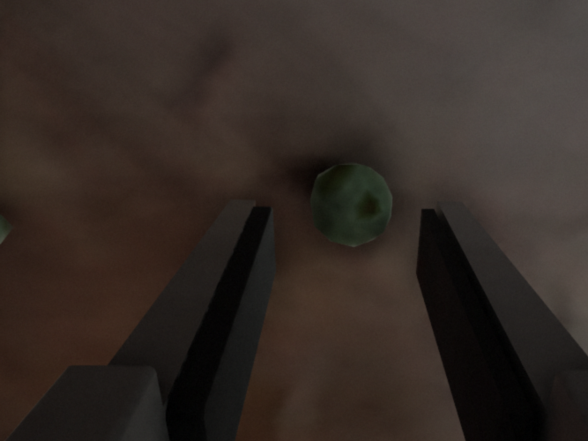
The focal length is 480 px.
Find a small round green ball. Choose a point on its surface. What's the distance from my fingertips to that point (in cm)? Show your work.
Where the fingertips would meet: at (345, 239), depth ~ 8.1 cm
Small round green ball: at (363, 216), depth ~ 7.2 cm
Forward = object depth - fingertip depth = 7.2 - 8.1 = -0.9 cm
Right of the fingertips ~ 0.3 cm
Down from the fingertips ~ -0.3 cm
Distance = sqrt(forward**2 + right**2 + down**2) = sqrt((-0.9)**2 + 0.3**2 + (-0.3)**2) = 1.0 cm
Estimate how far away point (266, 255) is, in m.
0.072
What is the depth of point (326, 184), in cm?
7.2
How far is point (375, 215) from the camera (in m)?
0.074
